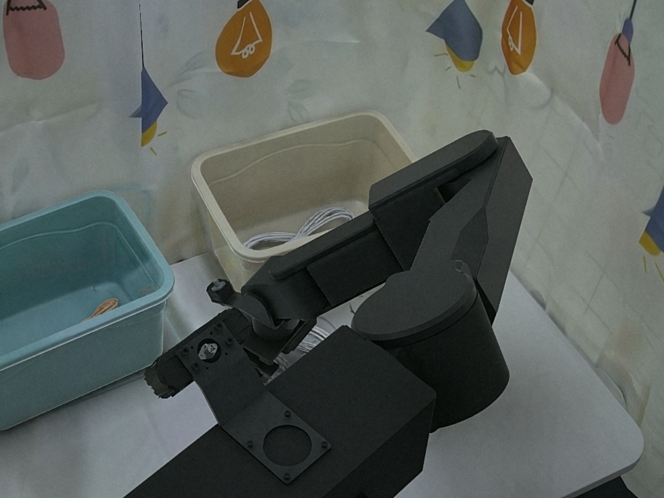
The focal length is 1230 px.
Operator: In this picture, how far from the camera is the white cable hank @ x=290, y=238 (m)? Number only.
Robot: 1.88
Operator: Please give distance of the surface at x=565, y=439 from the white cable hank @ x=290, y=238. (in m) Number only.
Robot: 0.52
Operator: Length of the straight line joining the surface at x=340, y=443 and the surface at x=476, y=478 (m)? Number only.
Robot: 0.66
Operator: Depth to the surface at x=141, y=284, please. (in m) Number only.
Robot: 1.72
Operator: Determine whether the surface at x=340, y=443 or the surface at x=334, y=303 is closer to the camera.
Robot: surface at x=340, y=443
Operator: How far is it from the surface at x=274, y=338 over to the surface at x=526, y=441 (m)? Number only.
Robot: 0.37
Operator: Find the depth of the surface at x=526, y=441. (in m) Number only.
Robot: 1.66
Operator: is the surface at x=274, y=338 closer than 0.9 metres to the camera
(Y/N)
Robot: N
